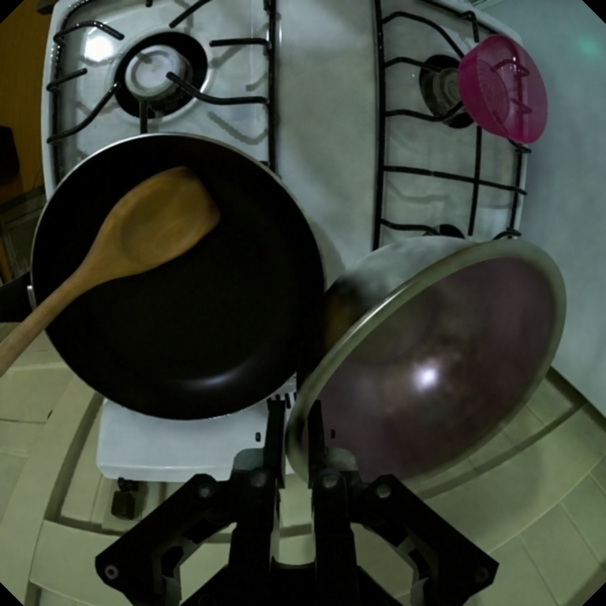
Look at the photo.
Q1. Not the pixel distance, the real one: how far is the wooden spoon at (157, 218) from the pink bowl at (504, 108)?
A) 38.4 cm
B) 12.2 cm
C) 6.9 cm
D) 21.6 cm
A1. A)

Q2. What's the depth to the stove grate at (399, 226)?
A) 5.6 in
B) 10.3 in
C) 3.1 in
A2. B)

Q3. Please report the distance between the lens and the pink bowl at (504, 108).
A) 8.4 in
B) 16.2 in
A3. A)

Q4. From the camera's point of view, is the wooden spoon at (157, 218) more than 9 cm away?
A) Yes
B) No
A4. A)

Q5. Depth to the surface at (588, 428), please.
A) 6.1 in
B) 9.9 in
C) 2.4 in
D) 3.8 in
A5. B)

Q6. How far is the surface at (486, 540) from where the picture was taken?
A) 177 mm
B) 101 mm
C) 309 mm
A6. A)

